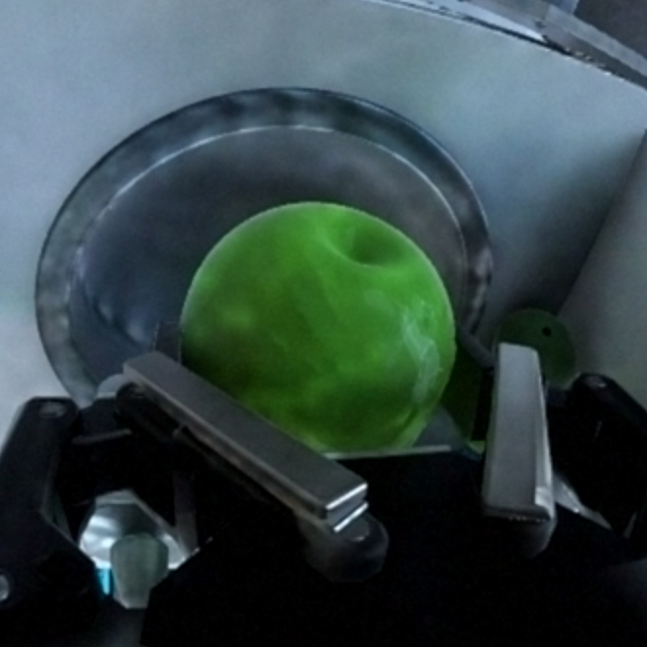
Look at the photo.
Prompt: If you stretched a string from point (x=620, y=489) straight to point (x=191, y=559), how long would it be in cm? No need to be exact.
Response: ~10 cm

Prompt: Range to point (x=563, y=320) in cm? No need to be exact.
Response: Approximately 23 cm.

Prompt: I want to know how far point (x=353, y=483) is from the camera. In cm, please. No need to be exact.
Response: 7 cm.

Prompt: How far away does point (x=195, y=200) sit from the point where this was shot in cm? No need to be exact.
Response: Point (x=195, y=200) sits about 22 cm away.

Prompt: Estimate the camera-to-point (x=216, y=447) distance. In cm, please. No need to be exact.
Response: Approximately 9 cm.

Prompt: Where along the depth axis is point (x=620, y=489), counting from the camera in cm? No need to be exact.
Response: Close to 12 cm.

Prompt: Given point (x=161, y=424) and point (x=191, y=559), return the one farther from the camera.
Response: The more distant is point (x=161, y=424).

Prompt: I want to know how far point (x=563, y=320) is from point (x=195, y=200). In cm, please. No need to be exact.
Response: About 16 cm.

